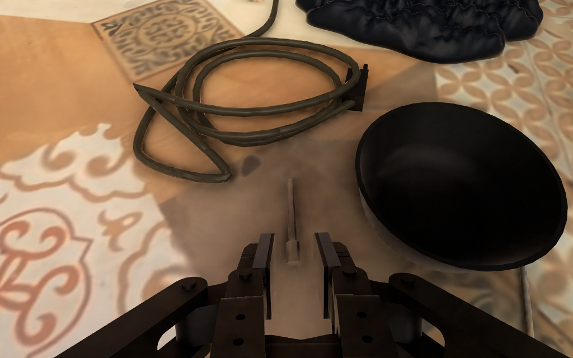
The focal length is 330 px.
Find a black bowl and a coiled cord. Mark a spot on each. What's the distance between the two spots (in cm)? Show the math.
Black bowl: at (506, 192), depth ≈ 18.8 cm
Coiled cord: at (355, 100), depth ≈ 23.9 cm
Offset in the image plane ≈ 10.1 cm
Depth offset = 23.9 - 18.8 = 5.1 cm
Total distance = √(offset in the image plane² + depth offset²) = √(10.1² + 5.1²) = 11.3 cm
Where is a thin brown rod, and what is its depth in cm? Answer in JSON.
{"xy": [294, 259], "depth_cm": 17.7}
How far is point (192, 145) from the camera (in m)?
0.232
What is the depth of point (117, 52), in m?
0.294
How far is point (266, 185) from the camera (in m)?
0.213
